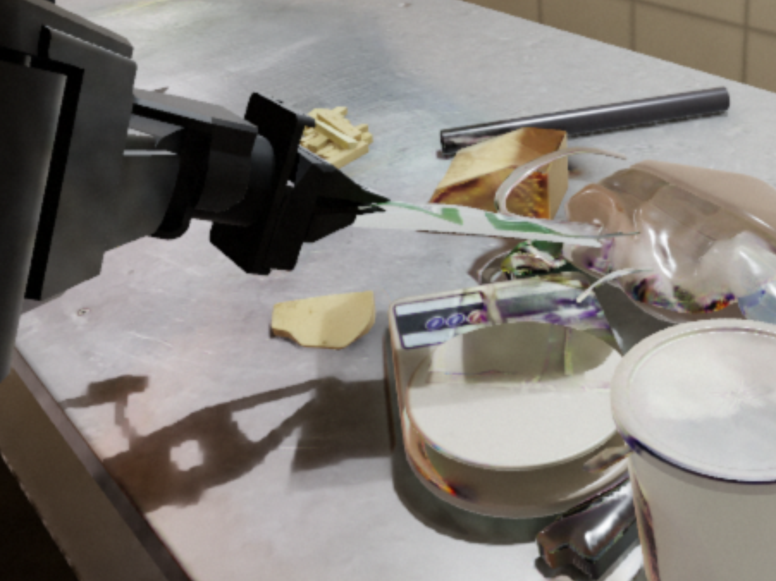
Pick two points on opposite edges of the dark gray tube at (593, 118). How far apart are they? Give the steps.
True size ≈ 30.2 cm
Edges: (440, 142), (729, 97)
Apparent size = √((729 - 440)² + (142 - 97)²) = 292 px
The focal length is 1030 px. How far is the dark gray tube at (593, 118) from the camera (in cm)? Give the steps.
Distance = focal length · true size / apparent size = 1030 · 30.2 / 292 = 106.5 cm
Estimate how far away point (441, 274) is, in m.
0.83
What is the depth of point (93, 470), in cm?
69.1
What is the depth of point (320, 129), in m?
1.06
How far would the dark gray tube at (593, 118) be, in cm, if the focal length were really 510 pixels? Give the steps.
Distance = focal length · true size / apparent size = 510 · 30.2 / 292 = 52.7 cm
